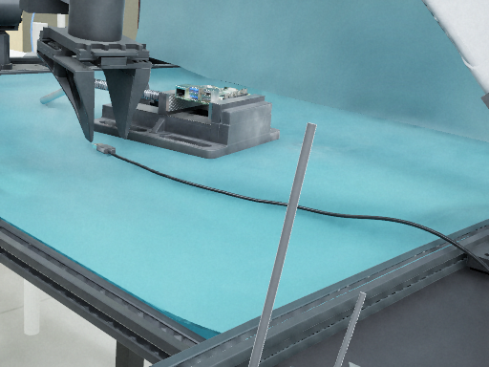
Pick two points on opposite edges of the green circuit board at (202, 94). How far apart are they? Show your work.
True size ≈ 8.6 cm
Endpoints: (174, 93), (243, 96)
Size in the image = √((243 − 174)² + (96 − 93)²) = 69 px
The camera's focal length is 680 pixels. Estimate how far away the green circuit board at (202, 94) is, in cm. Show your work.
Distance = focal length × true size / size in the image = 680 × 8.6 / 69 = 84.8 cm
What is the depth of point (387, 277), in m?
0.44
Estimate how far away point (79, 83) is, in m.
0.68
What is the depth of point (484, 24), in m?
0.53
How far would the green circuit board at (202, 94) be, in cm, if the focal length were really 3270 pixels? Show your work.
Distance = focal length × true size / size in the image = 3270 × 8.6 / 69 = 407.6 cm
